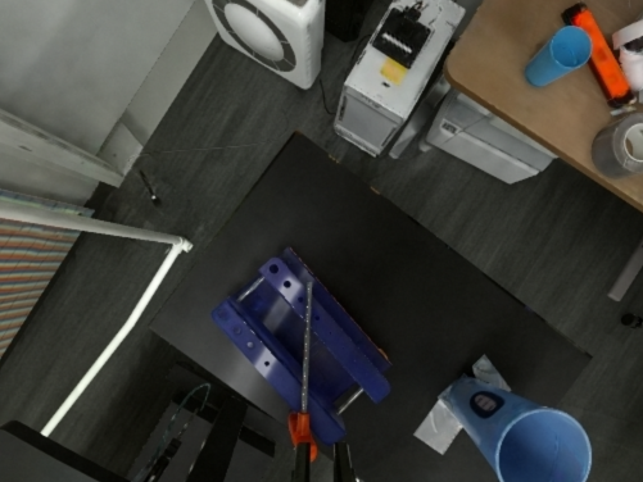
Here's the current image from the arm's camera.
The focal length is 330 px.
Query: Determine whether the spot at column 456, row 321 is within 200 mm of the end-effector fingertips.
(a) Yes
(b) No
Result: b
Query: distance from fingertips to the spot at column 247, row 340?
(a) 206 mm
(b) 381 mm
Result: a
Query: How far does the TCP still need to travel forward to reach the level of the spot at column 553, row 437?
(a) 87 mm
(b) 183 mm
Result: b
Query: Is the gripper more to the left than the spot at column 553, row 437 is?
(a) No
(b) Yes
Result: b
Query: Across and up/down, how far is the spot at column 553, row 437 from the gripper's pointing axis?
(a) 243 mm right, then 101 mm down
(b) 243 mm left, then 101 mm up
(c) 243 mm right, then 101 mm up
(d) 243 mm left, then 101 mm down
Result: a
